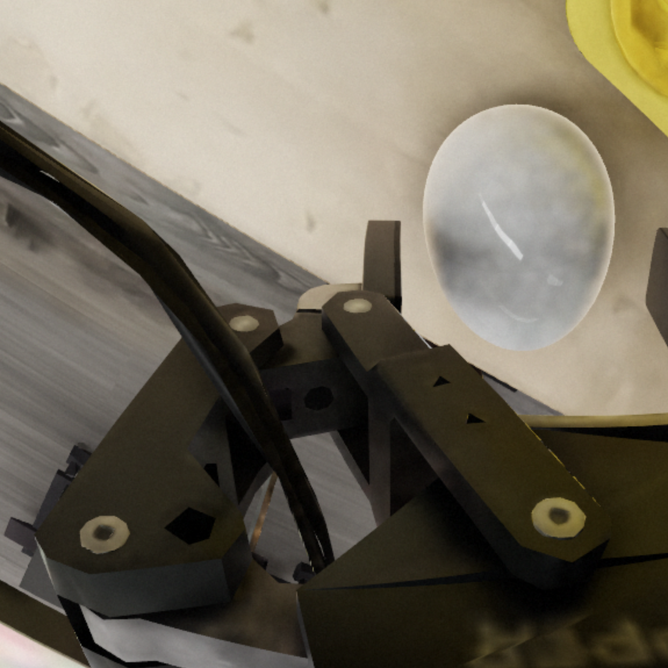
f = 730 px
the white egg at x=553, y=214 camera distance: 14.3 cm
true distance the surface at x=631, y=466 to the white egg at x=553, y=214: 6.9 cm
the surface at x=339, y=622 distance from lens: 7.3 cm
